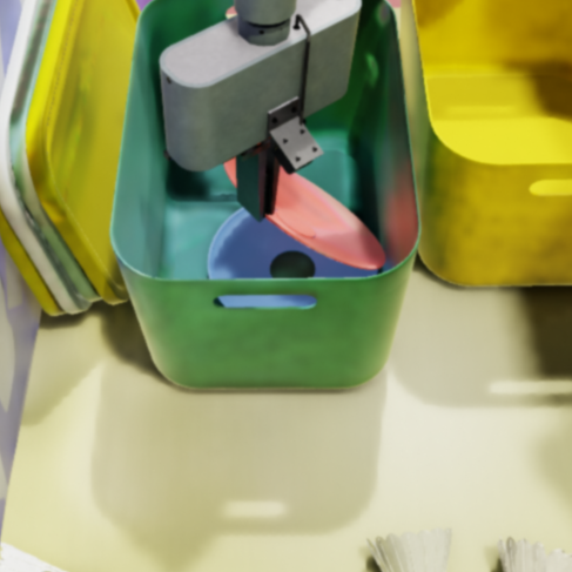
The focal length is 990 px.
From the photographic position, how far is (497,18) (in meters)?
1.03

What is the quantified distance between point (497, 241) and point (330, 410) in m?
0.20

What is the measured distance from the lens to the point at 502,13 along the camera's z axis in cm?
103.0

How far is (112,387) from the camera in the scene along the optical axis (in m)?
0.88

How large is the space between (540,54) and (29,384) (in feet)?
2.10

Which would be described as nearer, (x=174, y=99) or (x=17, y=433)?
(x=174, y=99)

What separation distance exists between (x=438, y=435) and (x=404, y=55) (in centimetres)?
36.4

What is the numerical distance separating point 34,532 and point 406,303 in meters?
0.38

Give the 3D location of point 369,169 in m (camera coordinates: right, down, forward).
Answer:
(0.084, -0.119, 1.002)

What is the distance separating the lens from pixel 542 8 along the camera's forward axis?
1.03m

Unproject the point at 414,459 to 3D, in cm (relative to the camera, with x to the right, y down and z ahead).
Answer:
(10.4, 14.1, 83.7)

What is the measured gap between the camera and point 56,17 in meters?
0.81

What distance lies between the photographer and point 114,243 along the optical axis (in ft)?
2.37

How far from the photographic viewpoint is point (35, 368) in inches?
34.90

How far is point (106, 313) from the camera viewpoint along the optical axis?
3.012ft
